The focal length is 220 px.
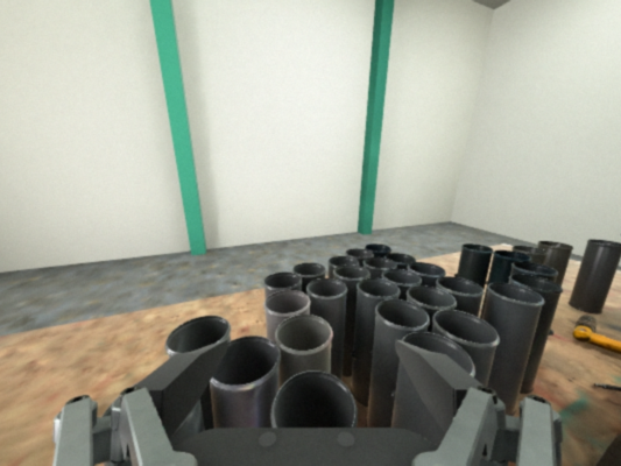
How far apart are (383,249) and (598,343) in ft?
2.200

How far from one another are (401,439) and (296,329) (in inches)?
13.95

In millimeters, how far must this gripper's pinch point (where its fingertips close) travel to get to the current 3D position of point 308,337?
269

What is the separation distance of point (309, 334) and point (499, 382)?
424 mm

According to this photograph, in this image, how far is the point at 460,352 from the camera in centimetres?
30.4

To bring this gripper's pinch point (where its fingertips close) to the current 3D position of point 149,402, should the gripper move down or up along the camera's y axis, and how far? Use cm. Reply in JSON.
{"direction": "up", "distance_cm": 2.4}

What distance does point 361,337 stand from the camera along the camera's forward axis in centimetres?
46.8

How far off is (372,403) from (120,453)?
0.469 meters

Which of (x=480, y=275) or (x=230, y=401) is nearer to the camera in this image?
(x=230, y=401)

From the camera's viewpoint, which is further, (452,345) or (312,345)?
(312,345)

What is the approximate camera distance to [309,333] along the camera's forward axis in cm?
39.1

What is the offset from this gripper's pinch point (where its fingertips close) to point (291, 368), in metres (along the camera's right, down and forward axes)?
(-0.027, 0.122, 0.162)

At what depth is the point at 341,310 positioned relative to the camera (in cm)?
46.0

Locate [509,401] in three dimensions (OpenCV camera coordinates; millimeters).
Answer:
(420, 358, 457)

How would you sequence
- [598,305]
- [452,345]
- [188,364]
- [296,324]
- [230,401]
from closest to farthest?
1. [188,364]
2. [230,401]
3. [452,345]
4. [296,324]
5. [598,305]

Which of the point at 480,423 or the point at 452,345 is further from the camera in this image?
the point at 452,345

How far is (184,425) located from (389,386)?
0.312m

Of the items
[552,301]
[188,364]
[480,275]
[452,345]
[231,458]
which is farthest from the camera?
[480,275]

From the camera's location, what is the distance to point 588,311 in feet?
2.712

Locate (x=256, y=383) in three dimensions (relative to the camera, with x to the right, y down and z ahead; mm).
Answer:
(-61, 174, 255)

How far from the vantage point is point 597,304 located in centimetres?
81.3

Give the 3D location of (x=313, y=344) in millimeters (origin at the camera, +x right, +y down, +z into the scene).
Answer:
(7, 200, 393)

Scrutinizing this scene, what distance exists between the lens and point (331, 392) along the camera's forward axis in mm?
270

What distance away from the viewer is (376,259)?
64.6 centimetres

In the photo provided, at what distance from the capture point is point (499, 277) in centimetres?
66.2

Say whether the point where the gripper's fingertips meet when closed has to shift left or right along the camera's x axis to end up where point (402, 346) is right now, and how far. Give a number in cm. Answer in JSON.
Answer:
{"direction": "right", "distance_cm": 5.1}

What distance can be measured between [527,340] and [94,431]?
2.049 ft
